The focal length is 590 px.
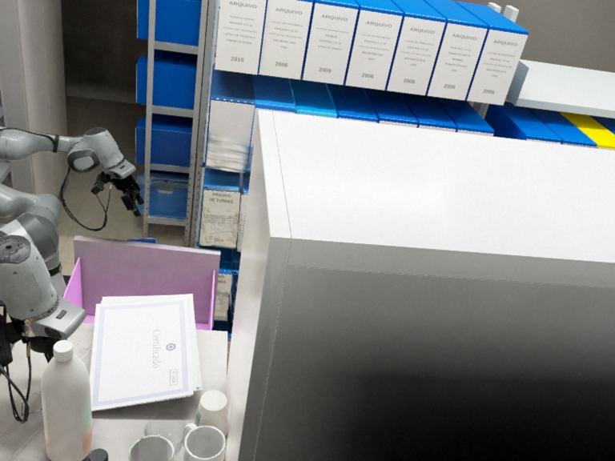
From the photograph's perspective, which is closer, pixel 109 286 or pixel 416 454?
pixel 416 454

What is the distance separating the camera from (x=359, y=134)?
967 mm

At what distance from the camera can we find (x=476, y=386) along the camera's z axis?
847mm

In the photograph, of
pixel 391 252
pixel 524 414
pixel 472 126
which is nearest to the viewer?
pixel 391 252

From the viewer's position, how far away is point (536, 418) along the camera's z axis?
90.3 cm

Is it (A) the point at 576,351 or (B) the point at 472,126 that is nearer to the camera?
(A) the point at 576,351

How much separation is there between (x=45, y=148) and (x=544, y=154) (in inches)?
68.56

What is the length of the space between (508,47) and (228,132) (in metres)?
0.928

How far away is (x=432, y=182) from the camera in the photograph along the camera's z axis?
858 millimetres

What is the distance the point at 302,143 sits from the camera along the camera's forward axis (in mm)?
899

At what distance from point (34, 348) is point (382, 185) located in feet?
2.402

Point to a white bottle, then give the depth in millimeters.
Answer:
(73, 396), 990 millimeters

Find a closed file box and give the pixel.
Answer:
(219,191)

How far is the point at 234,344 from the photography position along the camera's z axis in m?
1.148

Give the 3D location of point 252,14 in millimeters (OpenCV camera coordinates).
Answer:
(-160, -629, 1710)

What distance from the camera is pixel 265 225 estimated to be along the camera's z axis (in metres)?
0.728

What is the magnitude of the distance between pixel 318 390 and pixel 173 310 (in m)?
0.672

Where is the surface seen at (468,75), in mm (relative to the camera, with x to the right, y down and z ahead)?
(520, -499, 1890)

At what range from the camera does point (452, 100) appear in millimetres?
2209
